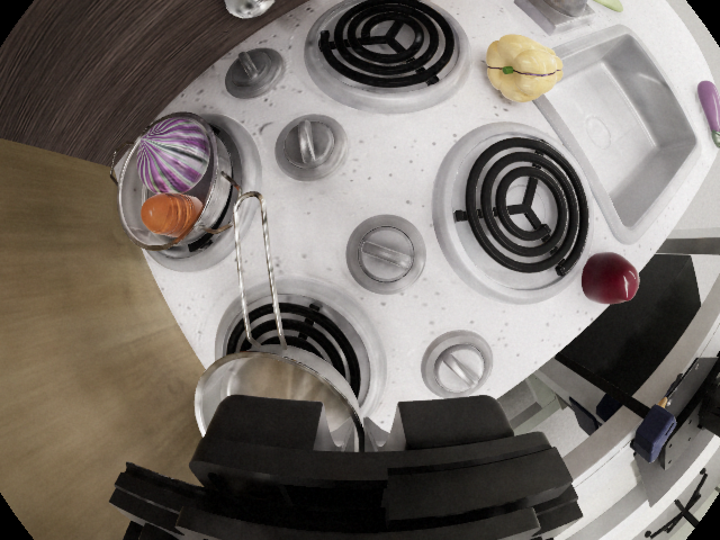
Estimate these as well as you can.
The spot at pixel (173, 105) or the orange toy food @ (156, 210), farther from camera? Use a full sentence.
Checking the spot at pixel (173, 105) against the orange toy food @ (156, 210), the farther from the camera turns out to be the spot at pixel (173, 105).
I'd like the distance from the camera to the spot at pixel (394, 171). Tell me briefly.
The depth of the spot at pixel (394, 171) is 19.1 cm.
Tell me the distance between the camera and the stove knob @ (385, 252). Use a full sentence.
In camera coordinates, the stove knob @ (385, 252) has a depth of 17.2 cm.
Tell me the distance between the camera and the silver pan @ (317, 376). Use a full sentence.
The range from the camera to the silver pan @ (317, 376) is 12.4 cm.
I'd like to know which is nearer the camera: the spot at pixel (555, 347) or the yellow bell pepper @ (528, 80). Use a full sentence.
Checking the spot at pixel (555, 347) against the yellow bell pepper @ (528, 80), the one with less depth is the yellow bell pepper @ (528, 80).
